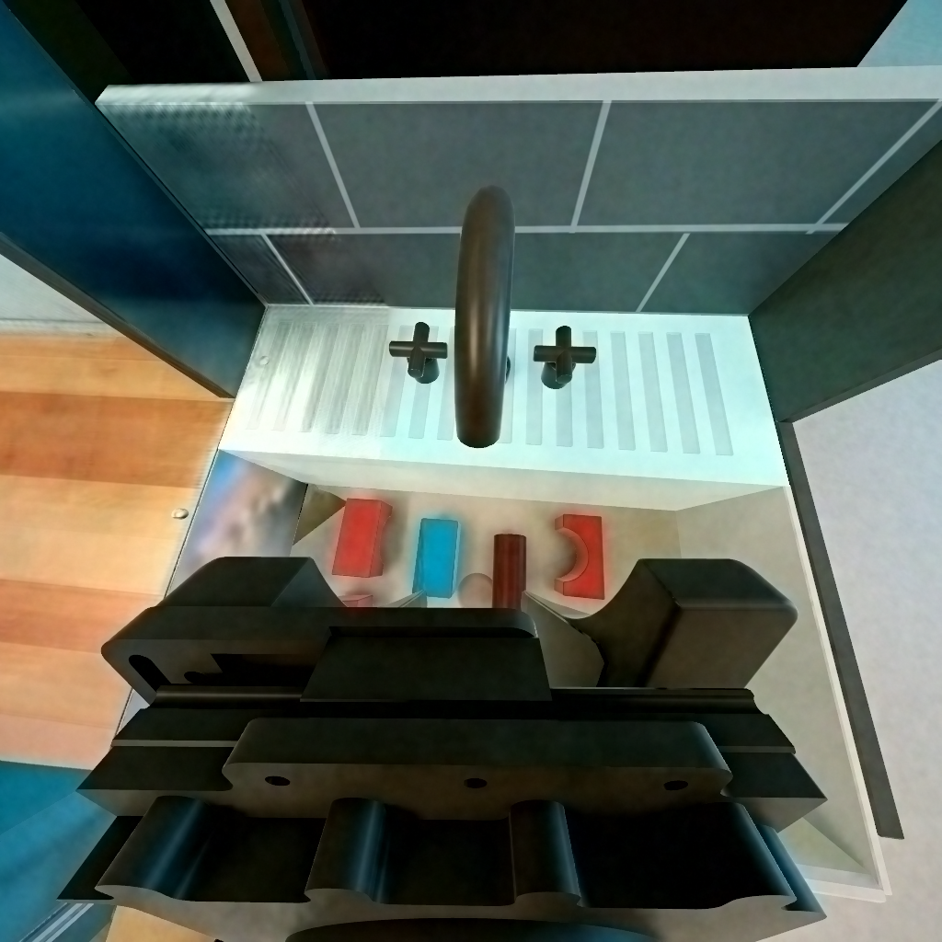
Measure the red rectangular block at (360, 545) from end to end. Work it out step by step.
Physical size ≈ 5.9 cm
Edge pixels: (356, 576), (368, 499)
Size in pixels = √((368 − 356)² + (576 − 499)²) = 78 px
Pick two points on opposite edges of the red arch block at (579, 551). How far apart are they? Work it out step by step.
Physical size ≈ 5.9 cm
Edge pixels: (579, 515), (579, 597)
Size in pixels = 597 − 515 = 82 px
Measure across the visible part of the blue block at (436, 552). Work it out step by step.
Physical size ≈ 5.6 cm
Edge pixels: (433, 596), (440, 519)
Size in pixels = √((440 − 433)² + (596 − 519)²) = 77 px
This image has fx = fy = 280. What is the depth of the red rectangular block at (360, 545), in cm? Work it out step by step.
Distance from the camera = focal length × physical size ÷ size in pixels = 280 × 5.9 ÷ 78 = 21.2 cm
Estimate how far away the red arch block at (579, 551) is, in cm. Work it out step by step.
Distance from the camera = focal length × physical size ÷ size in pixels = 280 × 5.9 ÷ 82 = 20.1 cm
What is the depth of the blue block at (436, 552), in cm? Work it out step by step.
Distance from the camera = focal length × physical size ÷ size in pixels = 280 × 5.6 ÷ 77 = 20.4 cm
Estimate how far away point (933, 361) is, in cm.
11.2
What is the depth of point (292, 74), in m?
0.616
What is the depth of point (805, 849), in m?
0.120
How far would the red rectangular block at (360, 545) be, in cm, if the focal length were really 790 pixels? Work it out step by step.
Distance from the camera = focal length × physical size ÷ size in pixels = 790 × 5.9 ÷ 78 = 59.8 cm
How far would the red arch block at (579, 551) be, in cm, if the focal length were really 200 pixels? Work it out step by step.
Distance from the camera = focal length × physical size ÷ size in pixels = 200 × 5.9 ÷ 82 = 14.4 cm
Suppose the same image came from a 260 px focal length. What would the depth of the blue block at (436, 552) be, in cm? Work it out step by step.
Distance from the camera = focal length × physical size ÷ size in pixels = 260 × 5.6 ÷ 77 = 18.9 cm
